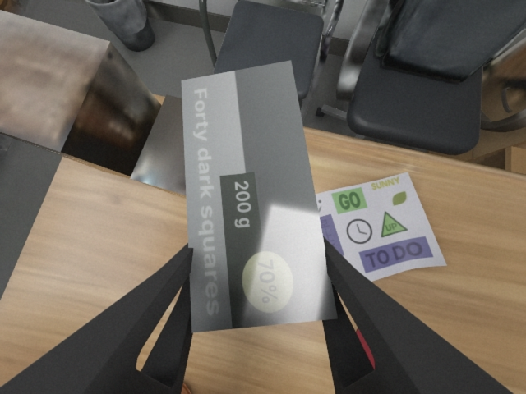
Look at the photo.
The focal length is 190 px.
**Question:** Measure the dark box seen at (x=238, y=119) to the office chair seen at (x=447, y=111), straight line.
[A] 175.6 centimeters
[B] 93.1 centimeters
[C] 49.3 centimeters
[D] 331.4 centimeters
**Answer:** [B]

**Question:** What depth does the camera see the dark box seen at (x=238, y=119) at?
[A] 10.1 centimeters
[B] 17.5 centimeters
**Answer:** [A]

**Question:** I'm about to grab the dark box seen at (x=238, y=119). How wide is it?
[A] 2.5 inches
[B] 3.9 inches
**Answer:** [A]

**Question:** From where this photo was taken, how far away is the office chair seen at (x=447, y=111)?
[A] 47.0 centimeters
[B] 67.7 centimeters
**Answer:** [B]

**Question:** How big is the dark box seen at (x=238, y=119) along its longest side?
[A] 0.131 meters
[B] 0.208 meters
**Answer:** [A]

